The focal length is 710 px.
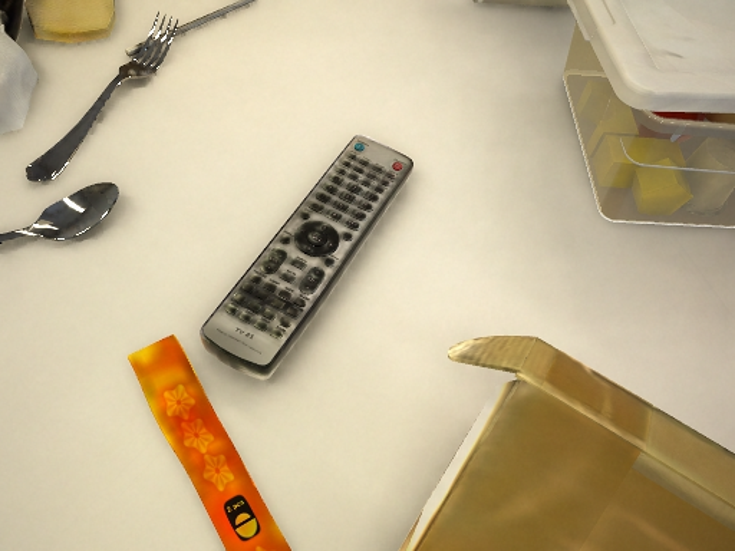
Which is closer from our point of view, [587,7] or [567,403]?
[567,403]

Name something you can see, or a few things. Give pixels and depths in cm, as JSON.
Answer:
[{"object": "remote", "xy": [290, 258], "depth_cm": 45.4}, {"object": "orange strip", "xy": [203, 434], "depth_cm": 40.2}, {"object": "metal spoon", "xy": [78, 217], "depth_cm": 47.7}]

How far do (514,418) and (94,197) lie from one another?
32.2 cm

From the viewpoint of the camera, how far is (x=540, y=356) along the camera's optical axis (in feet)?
1.096

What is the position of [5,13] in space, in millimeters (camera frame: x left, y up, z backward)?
(276, 199, -537)

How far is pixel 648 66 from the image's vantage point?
0.441 metres

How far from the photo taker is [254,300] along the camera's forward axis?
433mm

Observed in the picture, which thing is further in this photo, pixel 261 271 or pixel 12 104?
pixel 12 104

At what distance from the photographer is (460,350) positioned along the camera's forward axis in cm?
33.8

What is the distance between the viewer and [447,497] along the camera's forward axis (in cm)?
32.1

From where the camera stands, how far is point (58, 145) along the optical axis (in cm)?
51.0

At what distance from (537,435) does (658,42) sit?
0.294 metres

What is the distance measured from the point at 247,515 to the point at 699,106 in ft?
1.184

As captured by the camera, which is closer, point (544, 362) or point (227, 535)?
point (544, 362)

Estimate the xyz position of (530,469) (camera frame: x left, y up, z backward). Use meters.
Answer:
(-0.072, -0.086, -0.312)

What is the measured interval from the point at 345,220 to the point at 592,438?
232mm

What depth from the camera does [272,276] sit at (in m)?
0.445

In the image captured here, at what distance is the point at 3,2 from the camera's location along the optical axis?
0.542 meters
